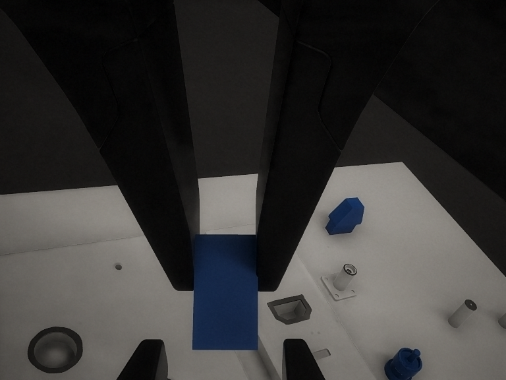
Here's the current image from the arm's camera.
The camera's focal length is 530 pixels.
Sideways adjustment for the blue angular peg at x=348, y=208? 2.6 inches to the right.
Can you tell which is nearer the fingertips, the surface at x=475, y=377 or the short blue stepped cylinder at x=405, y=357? The short blue stepped cylinder at x=405, y=357 is closer.
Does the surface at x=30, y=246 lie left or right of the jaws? Left, no doubt.
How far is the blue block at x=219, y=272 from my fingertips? Looks like 0.7 inches.
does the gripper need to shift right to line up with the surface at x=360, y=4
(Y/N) Y
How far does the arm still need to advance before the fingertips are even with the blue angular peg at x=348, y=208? Something like 7.5 inches.
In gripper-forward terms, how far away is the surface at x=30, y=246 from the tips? About 5.0 inches along the axis.
